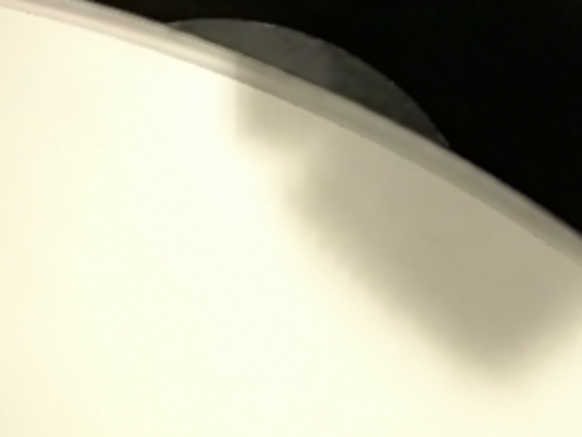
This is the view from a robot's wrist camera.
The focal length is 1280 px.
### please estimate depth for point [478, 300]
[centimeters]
Estimated at 36.8 centimeters.

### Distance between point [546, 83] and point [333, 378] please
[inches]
Roughly 42.7 inches.

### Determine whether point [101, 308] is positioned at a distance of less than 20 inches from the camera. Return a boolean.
True

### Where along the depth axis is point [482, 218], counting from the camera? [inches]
I'd say 14.2 inches.

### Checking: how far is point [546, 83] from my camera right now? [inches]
55.5 inches, roughly.

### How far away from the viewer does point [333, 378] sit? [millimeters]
Maybe 380 millimeters.

